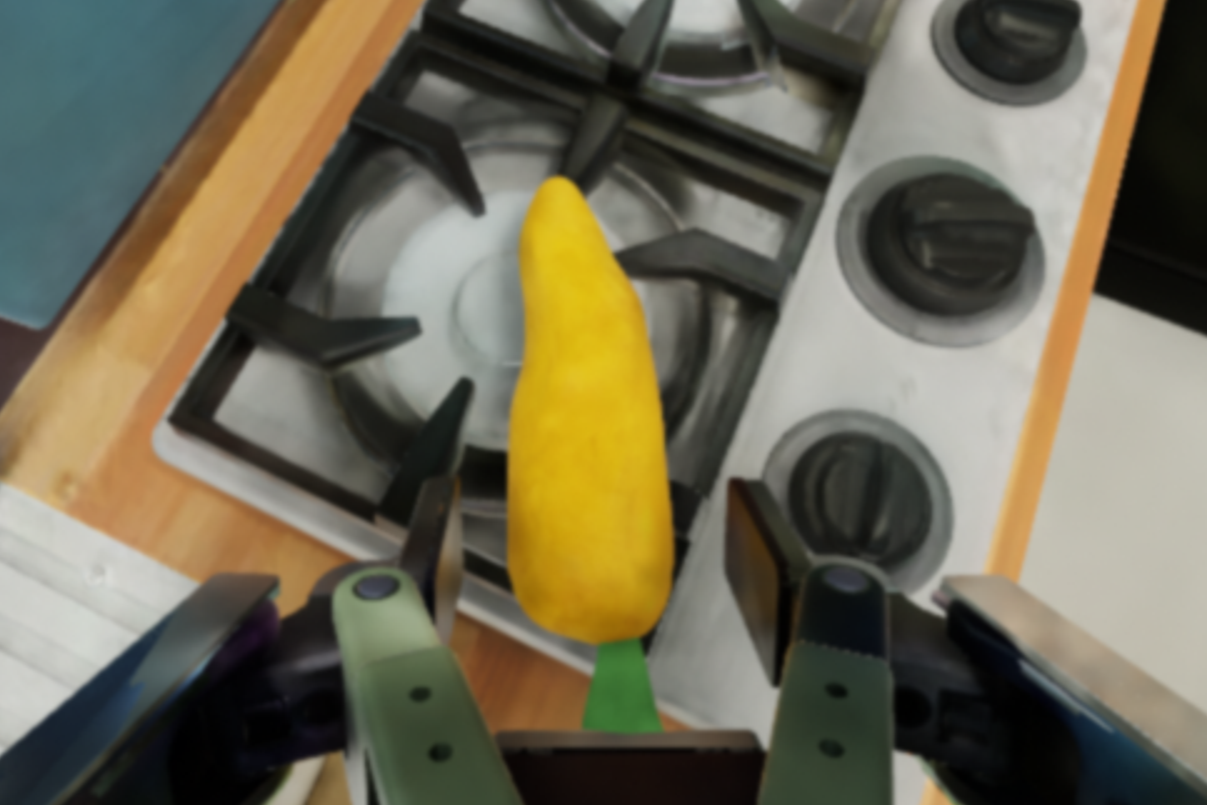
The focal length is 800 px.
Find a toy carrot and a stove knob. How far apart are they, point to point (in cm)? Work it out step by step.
Toy carrot: pixel (583, 528), depth ≈ 15.6 cm
Stove knob: pixel (973, 253), depth ≈ 21.7 cm
Gap in the image plane ≈ 12.2 cm
Depth gap = 21.7 - 15.6 = 6.1 cm
Distance = sqrt(gap in the image plane^2 + depth gap^2) = sqrt(12.2^2 + 6.1^2) = 13.6 cm
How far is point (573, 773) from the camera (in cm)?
8.5
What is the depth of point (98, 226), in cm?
19.3
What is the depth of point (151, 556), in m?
0.220
